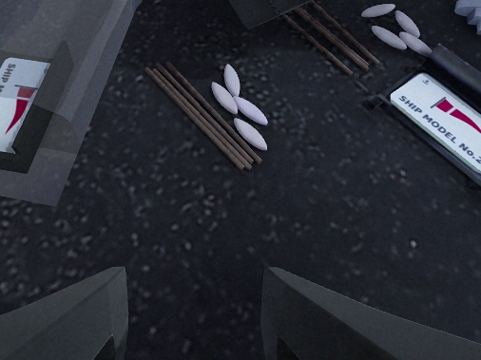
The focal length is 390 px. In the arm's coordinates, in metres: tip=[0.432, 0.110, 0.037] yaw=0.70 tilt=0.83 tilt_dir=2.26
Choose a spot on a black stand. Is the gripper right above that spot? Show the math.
Black stand: pixel (448, 106)
Where the gripper would land: (190, 334)
Error right in the image ~ 0.119 m
Error up in the image ~ 0.099 m
Image right, in the arm's axes = (cos(yaw), sin(yaw)) = (cos(0.70), sin(0.70)) = (0.765, 0.644)
Image up, in the arm's axes = (-sin(yaw), cos(yaw)) = (-0.644, 0.765)
Move = error right * image right + error up * image up = 0.119 * (0.765, 0.644) + 0.099 * (-0.644, 0.765) = (0.027, 0.152) m
New position = tip + move = (0.432, 0.110) + (0.027, 0.152) = (0.459, 0.262) m
Distance to move = sqrt(0.027**2 + 0.152**2) = 0.154 m
Lined up (within 0.02 m)? 0.154 >= 0.02, so no
